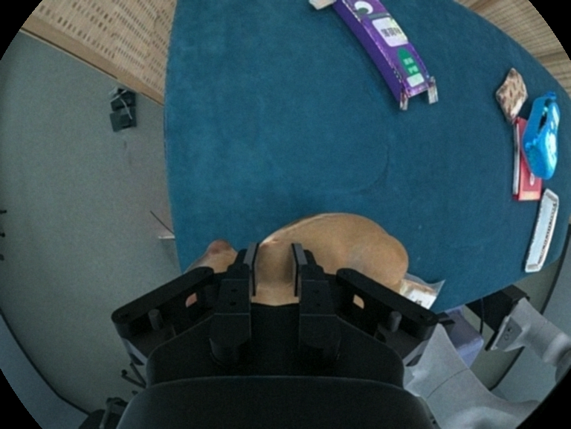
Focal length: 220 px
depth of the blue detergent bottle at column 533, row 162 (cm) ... 26.6
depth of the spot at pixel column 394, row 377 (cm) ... 4.7
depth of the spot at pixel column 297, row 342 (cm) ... 6.3
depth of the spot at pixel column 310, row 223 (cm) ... 17.9
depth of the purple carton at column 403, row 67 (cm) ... 24.2
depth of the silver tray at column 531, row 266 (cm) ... 38.7
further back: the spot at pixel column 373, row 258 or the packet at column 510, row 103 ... packet at column 510, row 103
